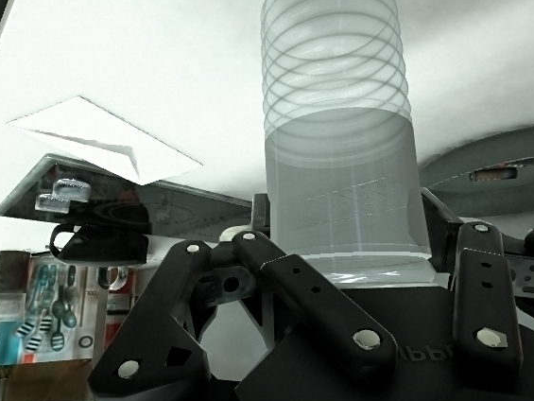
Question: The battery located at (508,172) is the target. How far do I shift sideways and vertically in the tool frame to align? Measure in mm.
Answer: 258 mm right and 78 mm down

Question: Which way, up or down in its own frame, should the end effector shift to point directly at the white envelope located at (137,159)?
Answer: Down

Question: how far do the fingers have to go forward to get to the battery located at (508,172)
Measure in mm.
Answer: 258 mm

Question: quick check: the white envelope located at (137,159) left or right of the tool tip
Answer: Left

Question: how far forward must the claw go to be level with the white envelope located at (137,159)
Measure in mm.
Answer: 214 mm

